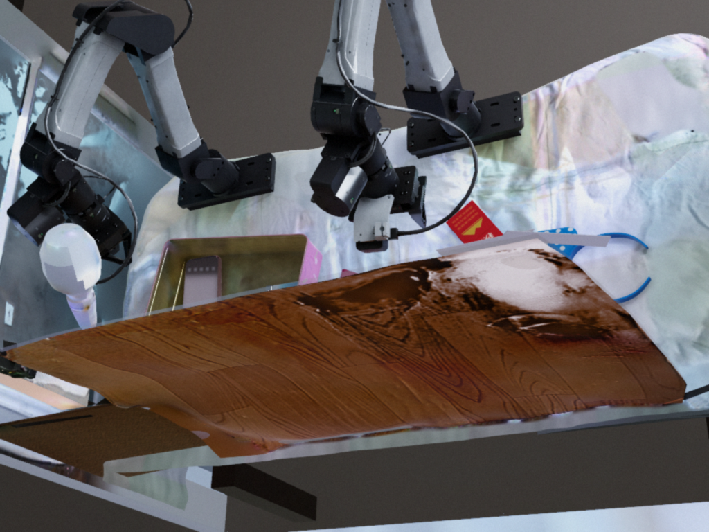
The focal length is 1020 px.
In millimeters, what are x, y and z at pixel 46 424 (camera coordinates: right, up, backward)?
(-474, -244, -1561)

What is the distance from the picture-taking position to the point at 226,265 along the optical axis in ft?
5.900

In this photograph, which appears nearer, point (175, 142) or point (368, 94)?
point (368, 94)

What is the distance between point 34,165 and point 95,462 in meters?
0.535

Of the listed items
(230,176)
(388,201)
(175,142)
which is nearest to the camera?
(388,201)

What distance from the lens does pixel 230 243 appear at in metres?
1.763

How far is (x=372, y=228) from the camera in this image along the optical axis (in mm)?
1445

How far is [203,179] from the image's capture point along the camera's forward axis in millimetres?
1768

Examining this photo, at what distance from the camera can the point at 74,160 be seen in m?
1.557

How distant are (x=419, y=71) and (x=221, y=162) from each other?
1.432 ft

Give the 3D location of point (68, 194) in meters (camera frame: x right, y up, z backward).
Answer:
(-0.445, 0.111, -1.584)

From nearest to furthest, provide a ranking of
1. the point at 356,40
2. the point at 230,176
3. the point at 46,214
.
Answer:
the point at 356,40, the point at 46,214, the point at 230,176

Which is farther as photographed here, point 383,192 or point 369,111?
point 383,192

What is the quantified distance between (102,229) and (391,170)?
0.515 metres

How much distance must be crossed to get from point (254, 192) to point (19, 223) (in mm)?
439

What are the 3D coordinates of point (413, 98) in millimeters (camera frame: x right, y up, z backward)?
(91, 256, -1556)

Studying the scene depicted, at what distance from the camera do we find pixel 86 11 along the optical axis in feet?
5.015

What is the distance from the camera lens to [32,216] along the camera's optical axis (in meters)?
1.562

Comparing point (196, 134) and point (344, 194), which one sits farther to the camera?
point (196, 134)

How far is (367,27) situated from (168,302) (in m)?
0.686

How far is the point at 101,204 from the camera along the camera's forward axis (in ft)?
5.410

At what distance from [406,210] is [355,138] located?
0.483ft

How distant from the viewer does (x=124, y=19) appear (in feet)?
4.945
